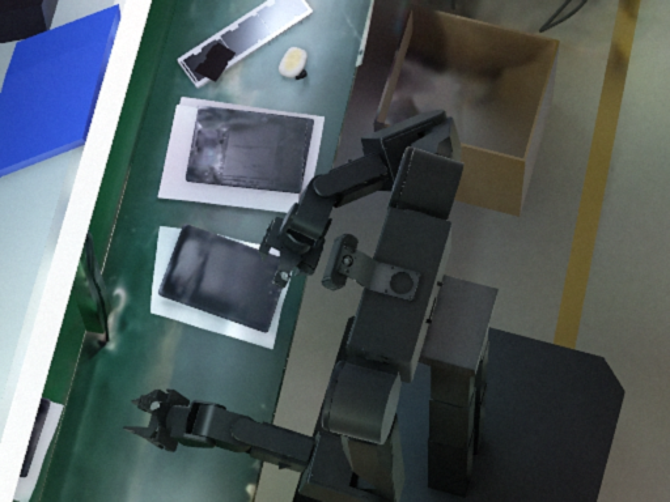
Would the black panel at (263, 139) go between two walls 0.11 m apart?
No
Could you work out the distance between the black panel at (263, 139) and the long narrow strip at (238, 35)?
Roughly 0.24 m
